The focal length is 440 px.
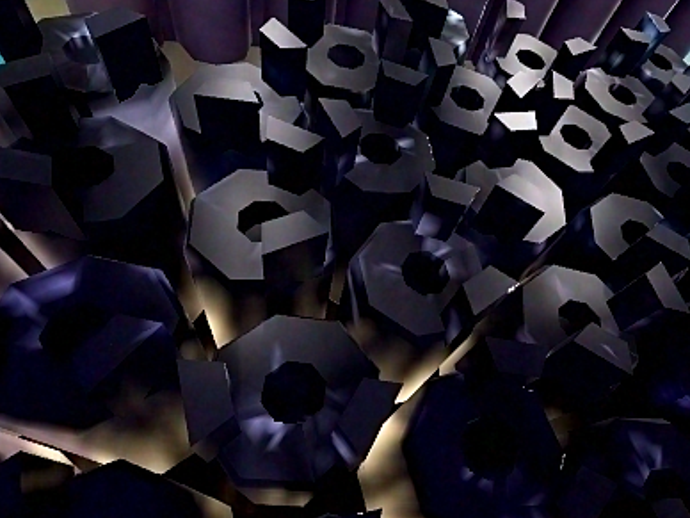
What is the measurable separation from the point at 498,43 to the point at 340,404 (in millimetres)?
95

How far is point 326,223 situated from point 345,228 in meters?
0.02

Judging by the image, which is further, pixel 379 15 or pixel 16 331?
pixel 379 15

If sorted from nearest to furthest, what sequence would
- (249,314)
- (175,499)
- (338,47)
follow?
1. (175,499)
2. (249,314)
3. (338,47)

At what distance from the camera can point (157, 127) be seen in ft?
0.32

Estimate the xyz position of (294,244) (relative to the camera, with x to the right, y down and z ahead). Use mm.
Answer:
(-6, -2, 62)

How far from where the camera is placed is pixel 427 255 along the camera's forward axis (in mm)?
78

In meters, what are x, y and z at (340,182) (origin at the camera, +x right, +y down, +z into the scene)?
(0.000, -0.014, 0.084)

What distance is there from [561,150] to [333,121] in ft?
0.18

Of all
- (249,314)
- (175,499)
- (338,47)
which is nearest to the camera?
(175,499)

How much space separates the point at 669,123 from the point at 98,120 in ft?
0.39

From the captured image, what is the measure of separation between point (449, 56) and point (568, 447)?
0.259ft

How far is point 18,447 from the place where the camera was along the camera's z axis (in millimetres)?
79

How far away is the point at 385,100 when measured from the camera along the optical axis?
87 millimetres

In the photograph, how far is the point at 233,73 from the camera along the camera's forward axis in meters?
0.09

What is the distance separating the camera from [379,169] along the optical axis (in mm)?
85

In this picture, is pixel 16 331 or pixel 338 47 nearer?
pixel 16 331

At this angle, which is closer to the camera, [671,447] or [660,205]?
[671,447]

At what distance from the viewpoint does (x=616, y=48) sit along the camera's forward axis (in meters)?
0.11

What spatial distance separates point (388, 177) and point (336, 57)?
0.04 m

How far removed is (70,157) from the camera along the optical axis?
0.263ft

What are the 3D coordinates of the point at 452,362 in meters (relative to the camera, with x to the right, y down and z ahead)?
(0.027, 0.025, 0.105)

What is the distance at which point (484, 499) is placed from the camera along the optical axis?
0.188 feet
